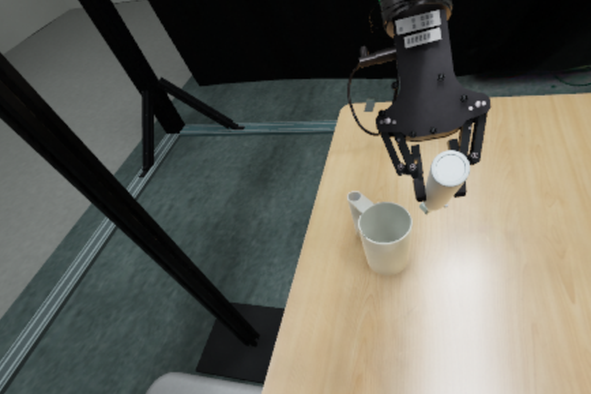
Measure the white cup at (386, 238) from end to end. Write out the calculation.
Real size: about 11.2 cm
Edge pixels: (377, 203), (396, 273)
Size in the image = sqrt((396 - 377)^2 + (273 - 203)^2) = 73 px
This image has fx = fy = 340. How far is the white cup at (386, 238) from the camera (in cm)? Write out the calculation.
Depth = focal length * real size / size in the image = 340 * 11.2 / 73 = 52.2 cm
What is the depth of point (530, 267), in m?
0.506
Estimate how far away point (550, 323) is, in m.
0.454
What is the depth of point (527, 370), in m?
0.426
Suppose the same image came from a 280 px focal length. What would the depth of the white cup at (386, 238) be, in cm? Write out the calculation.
Depth = focal length * real size / size in the image = 280 * 11.2 / 73 = 43.0 cm
